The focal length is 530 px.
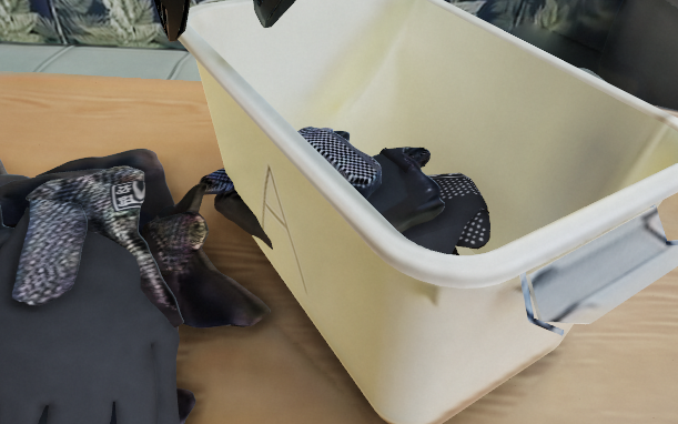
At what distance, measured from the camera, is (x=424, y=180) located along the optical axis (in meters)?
0.362

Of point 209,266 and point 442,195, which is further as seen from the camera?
point 442,195

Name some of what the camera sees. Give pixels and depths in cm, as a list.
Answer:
- crumpled glove (63, 200): 31.2 cm
- pale yellow plastic bin (446, 350): 21.8 cm

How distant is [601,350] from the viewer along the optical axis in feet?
1.074

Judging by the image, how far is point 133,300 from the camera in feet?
0.908

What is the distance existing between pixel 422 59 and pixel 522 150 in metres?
0.112

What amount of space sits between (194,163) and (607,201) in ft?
1.167

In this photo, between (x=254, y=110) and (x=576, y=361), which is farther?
(x=576, y=361)

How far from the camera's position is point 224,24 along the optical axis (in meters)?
0.350

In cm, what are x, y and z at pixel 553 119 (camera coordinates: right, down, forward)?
(12.9, -5.6, 30.7)

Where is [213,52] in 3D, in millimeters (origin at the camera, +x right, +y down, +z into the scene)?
(-68, -86, 287)

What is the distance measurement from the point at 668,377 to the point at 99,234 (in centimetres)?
34.6

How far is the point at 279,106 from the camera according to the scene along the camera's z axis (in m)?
0.403

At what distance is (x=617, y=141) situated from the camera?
0.276 m

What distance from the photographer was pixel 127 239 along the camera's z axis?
300mm

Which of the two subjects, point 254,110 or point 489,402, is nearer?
point 254,110

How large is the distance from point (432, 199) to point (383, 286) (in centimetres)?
14.9

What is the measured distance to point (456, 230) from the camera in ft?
1.085
